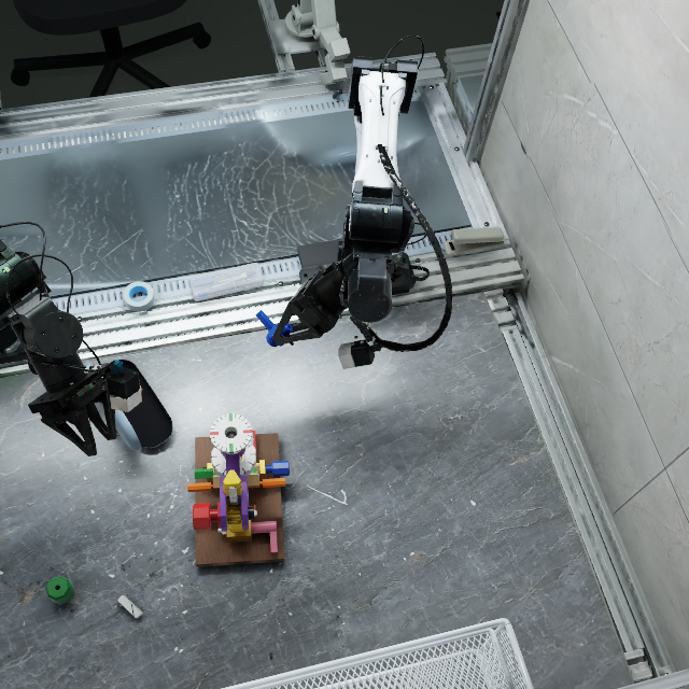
| the green cap at (x=60, y=598) observed depth | 4.0 feet |
| the beige stapler at (x=465, y=237) depth value | 5.1 feet |
| the wire mesh basket at (x=469, y=632) z distance from camera | 2.9 feet |
| the tape roll at (x=132, y=304) camera range | 4.8 feet |
